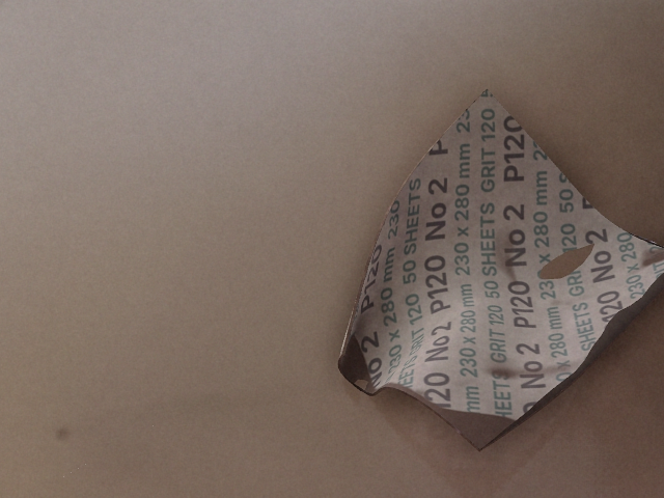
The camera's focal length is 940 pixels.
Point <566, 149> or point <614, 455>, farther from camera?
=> point <566, 149>
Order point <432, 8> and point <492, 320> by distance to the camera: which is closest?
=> point <492, 320>
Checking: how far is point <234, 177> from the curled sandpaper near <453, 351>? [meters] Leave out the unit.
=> 0.117
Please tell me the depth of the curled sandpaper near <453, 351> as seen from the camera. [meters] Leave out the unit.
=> 0.295
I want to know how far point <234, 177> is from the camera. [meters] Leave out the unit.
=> 0.362
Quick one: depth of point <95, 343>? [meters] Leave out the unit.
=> 0.333
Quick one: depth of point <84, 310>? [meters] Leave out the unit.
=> 0.340
